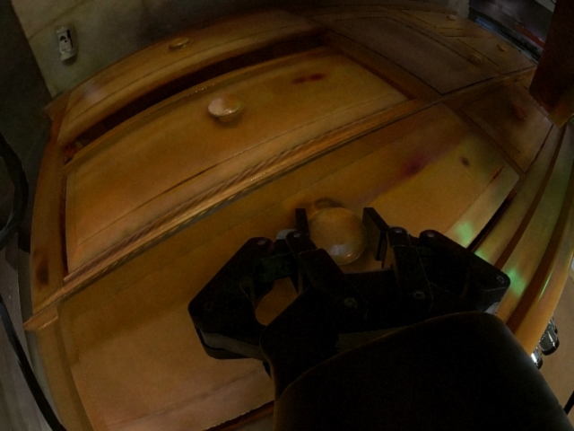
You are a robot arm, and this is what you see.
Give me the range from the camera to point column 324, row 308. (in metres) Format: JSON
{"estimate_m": 0.081}

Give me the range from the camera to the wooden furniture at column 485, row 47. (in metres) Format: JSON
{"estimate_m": 0.496}

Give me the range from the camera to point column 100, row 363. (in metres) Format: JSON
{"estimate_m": 0.134}

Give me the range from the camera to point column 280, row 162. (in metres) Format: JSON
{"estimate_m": 0.252}

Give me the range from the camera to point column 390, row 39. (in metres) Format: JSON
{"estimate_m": 0.448}

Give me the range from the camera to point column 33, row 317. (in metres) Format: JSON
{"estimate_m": 0.159}

